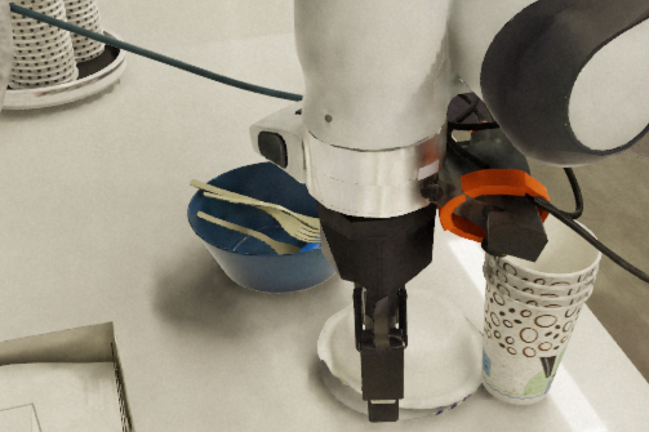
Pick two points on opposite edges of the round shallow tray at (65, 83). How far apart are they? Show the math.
Real span ≈ 16.5 cm
Endpoints: (5, 109), (125, 58)
Span in the image = √((125 − 5)² + (109 − 58)²) = 130 px
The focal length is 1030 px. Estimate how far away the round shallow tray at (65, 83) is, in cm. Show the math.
Distance = focal length × real span ÷ span in the image = 1030 × 16.5 ÷ 130 = 130.7 cm
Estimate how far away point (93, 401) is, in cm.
74.8
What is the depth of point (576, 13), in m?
0.509
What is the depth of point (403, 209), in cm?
61.3
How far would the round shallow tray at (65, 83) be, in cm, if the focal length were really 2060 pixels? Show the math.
Distance = focal length × real span ÷ span in the image = 2060 × 16.5 ÷ 130 = 261.5 cm
